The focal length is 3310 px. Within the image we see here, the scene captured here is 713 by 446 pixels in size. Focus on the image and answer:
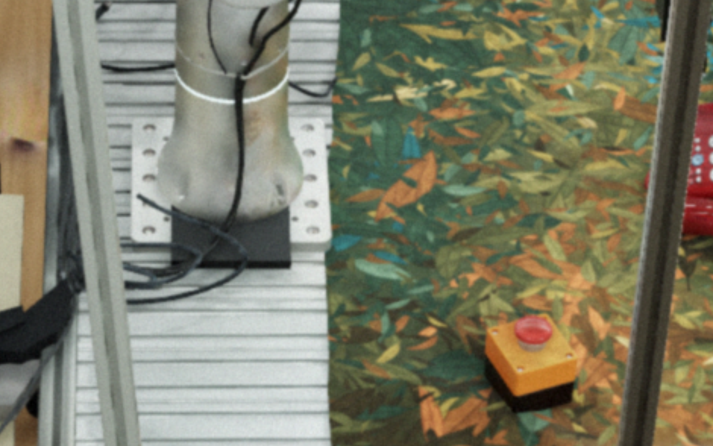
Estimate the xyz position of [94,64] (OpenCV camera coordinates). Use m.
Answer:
(-0.227, -0.138, 2.876)

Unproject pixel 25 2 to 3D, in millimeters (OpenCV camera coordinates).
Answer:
(-522, -348, 5218)

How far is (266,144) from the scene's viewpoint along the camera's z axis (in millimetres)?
3604

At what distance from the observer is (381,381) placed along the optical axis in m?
3.467

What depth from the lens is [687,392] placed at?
347.7 centimetres

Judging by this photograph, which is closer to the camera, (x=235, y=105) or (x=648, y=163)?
(x=235, y=105)

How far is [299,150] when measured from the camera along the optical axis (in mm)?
3739

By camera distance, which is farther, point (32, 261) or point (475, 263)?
point (32, 261)

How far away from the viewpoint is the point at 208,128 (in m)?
3.578

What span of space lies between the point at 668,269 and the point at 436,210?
72.6cm

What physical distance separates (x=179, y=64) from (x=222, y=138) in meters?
0.094

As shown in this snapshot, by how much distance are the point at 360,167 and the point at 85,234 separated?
788 millimetres

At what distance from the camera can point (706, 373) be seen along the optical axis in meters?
3.499

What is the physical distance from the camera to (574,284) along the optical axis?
360.3cm

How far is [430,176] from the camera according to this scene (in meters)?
3.736

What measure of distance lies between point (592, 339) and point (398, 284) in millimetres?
222

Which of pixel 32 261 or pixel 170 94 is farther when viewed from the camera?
pixel 32 261
